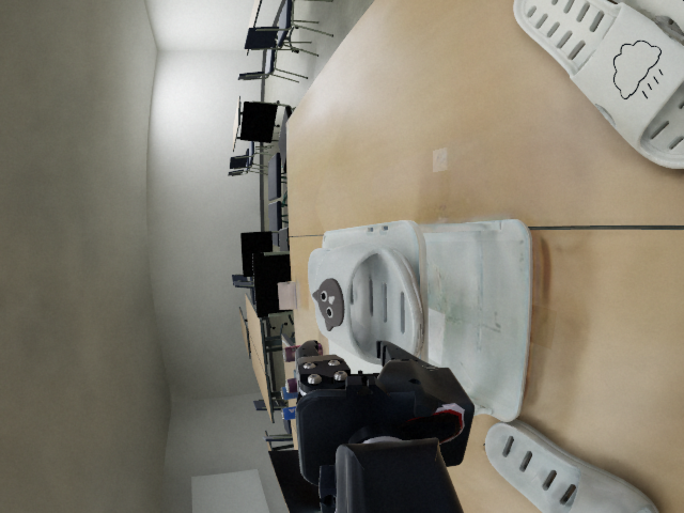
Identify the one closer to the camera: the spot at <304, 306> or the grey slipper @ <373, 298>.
The grey slipper @ <373, 298> is closest.
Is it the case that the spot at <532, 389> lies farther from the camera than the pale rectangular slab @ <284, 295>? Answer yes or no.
No.
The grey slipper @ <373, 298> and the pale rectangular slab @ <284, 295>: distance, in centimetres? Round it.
I'd say 113 centimetres.
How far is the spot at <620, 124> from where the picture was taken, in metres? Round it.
I'd estimate 0.18 metres.
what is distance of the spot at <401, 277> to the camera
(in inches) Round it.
Maybe 9 inches.
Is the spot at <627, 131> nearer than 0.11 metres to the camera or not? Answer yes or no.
No.
